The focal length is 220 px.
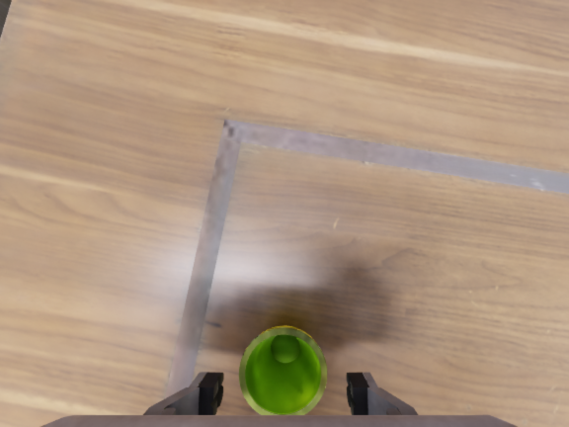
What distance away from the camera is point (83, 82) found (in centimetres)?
20.6

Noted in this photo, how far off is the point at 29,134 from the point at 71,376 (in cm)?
20.2

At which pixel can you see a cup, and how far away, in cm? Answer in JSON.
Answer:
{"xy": [270, 368], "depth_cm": 16.7}

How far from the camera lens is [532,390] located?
16.7cm

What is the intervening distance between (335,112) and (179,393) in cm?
22.1

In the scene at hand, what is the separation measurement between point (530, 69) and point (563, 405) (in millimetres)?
282

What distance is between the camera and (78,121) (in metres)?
0.20

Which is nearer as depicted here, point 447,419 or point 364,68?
point 447,419

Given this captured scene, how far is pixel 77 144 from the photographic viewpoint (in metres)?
0.20

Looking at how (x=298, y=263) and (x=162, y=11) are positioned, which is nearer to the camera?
(x=298, y=263)

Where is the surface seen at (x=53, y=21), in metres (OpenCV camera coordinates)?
(-0.202, -0.170, 0.212)

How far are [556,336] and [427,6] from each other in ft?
0.99

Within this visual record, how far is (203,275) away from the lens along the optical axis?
0.19 meters

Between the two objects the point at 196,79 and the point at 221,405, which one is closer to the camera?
the point at 221,405

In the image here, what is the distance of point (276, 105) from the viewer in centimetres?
19.5

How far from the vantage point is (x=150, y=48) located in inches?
8.07

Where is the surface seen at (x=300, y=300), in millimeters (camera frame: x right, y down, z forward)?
(15, 71, 182)

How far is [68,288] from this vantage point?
7.62 inches
